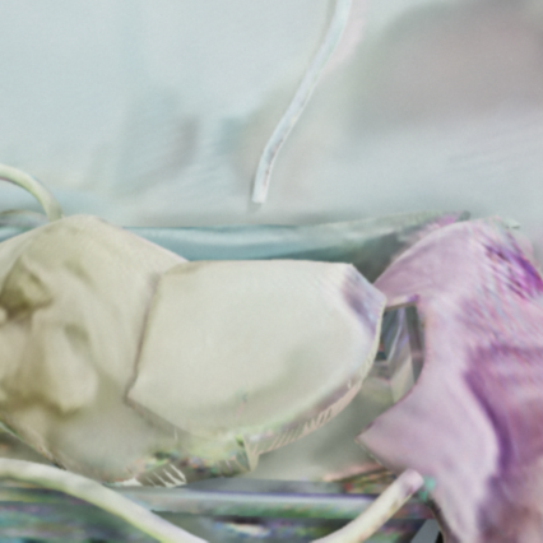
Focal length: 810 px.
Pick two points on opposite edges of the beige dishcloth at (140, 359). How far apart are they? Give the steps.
Actual span ≈ 8.3 cm
Edges: (117, 485), (162, 247)
Span in the image = √((162 - 117)² + (485 - 247)²) = 242 px
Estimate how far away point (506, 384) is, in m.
0.26
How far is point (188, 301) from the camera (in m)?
0.25
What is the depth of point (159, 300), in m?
0.25
